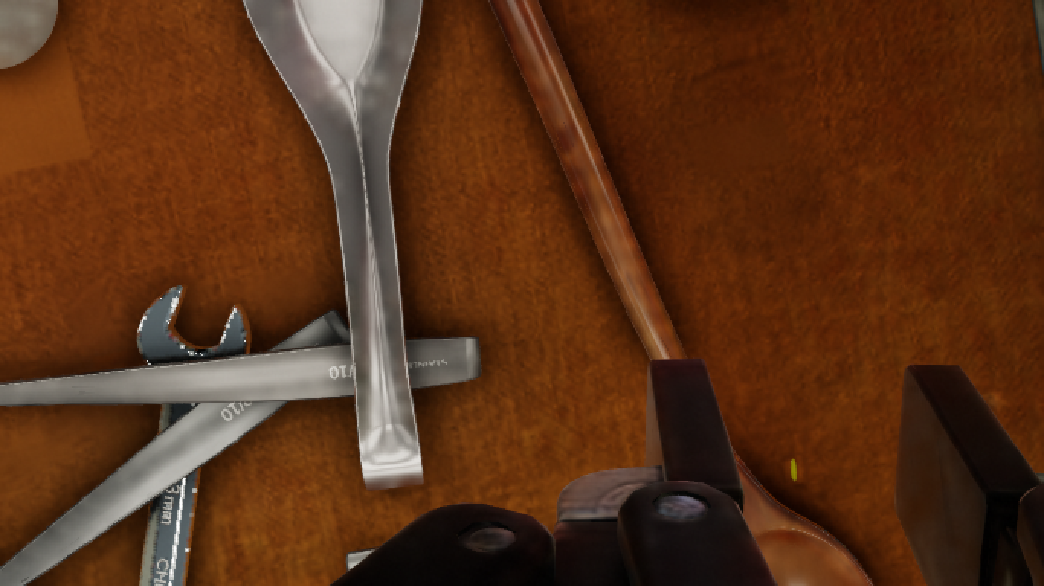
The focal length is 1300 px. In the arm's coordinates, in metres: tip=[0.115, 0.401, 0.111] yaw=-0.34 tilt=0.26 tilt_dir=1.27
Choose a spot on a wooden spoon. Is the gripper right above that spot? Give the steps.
Wooden spoon: pixel (643, 292)
Spot straight below the gripper: (694, 322)
Gap right in the picture ≈ -0.013 m
Gap up in the picture ≈ 0.008 m
Picture right, in the arm's axes = (cos(yaw), sin(yaw)) = (cos(-0.34), sin(-0.34)) = (0.943, -0.333)
Picture up, in the arm's axes = (-sin(yaw), cos(yaw)) = (0.333, 0.943)
Move = gap right × picture right + gap up × picture up = -0.013 × (0.943, -0.333) + 0.008 × (0.333, 0.943) = (-0.010, 0.012) m
Target = tip + move = (0.115, 0.401) + (-0.010, 0.012) = (0.105, 0.413) m
Distance to move = √((-0.010)² + 0.012²) = 0.016 m
Lined up (within 0.02 m)? 0.016 < 0.02, so yes
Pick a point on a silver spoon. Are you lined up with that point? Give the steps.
Silver spoon: pixel (342, 9)
Spot straight below the gripper: (694, 322)
Gap right in the picture ≈ -0.089 m
Gap up in the picture ≈ 0.078 m
Picture right, in the arm's axes = (cos(yaw), sin(yaw)) = (cos(-0.34), sin(-0.34)) = (0.943, -0.333)
Picture up, in the arm's axes = (-sin(yaw), cos(yaw)) = (0.333, 0.943)
Move = gap right × picture right + gap up × picture up = -0.089 × (0.943, -0.333) + 0.078 × (0.333, 0.943) = (-0.058, 0.103) m
Target = tip + move = (0.115, 0.401) + (-0.058, 0.103) = (0.057, 0.504) m
Distance to move = √((-0.058)² + 0.103²) = 0.118 m
Lined up (within 0.02 m)? 0.118 ≥ 0.02, so no
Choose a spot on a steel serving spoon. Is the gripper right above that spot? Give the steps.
Steel serving spoon: pixel (248, 371)
Spot straight below the gripper: (694, 322)
Gap right in the picture ≈ -0.111 m
Gap up in the picture ≈ -0.013 m
Picture right, in the arm's axes = (cos(yaw), sin(yaw)) = (cos(-0.34), sin(-0.34)) = (0.943, -0.333)
Picture up, in the arm's axes = (-sin(yaw), cos(yaw)) = (0.333, 0.943)
Move = gap right × picture right + gap up × picture up = -0.111 × (0.943, -0.333) + (-0.013) × (0.333, 0.943) = (-0.109, 0.025) m
Target = tip + move = (0.115, 0.401) + (-0.109, 0.025) = (0.006, 0.426) m
Distance to move = √((-0.109)² + 0.025²) = 0.112 m
Lined up (within 0.02 m)? 0.112 ≥ 0.02, so no
